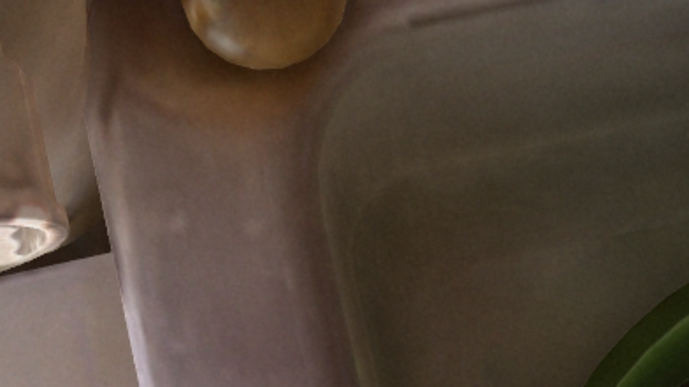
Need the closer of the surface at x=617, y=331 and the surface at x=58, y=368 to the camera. the surface at x=58, y=368
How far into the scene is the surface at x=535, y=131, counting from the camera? 0.402 meters
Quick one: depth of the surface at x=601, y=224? 0.442 meters
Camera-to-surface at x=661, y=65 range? 0.360 meters
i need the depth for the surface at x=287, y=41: 0.284 meters
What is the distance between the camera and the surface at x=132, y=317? 0.288 meters
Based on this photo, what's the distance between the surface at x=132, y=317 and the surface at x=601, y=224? 0.197 meters
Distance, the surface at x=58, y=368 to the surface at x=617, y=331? 0.182 meters
